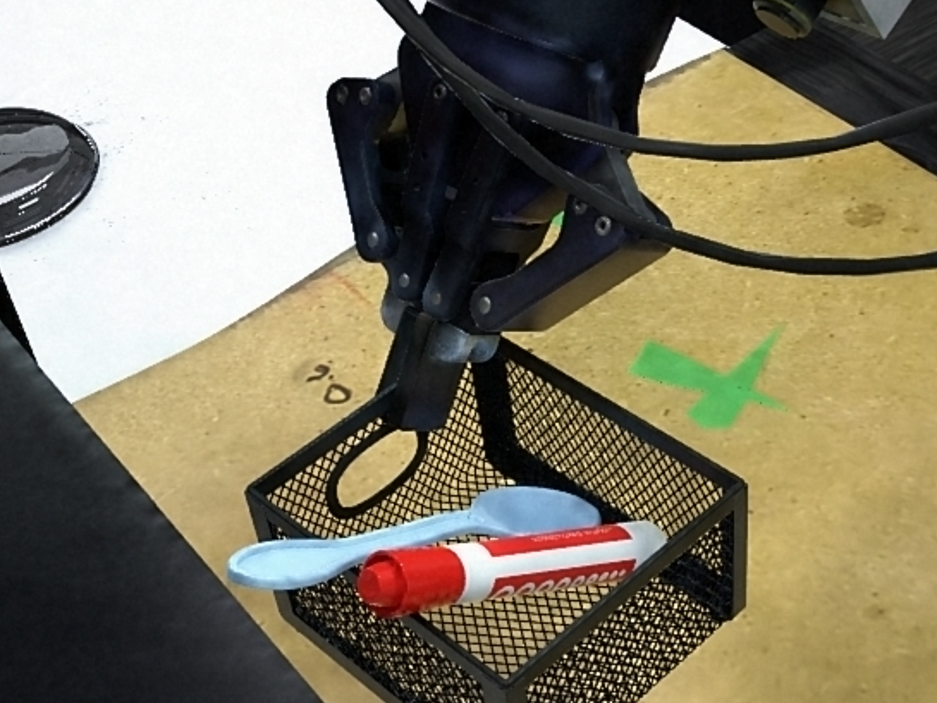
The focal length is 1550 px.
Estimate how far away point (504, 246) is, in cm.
46.4
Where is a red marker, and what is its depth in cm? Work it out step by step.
Position in the image: (619, 554)
Edges: (554, 531), (562, 589)
Size in the image = sqrt((562 - 554)**2 + (589 - 531)**2) = 59 px
True size ~ 1.7 cm
Distance from the camera = focal length * true size / size in the image = 1550 * 1.7 / 59 = 44.7 cm
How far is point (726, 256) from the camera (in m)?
0.419
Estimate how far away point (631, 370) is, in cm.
70.4
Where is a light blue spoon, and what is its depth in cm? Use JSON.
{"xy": [513, 513], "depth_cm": 50.0}
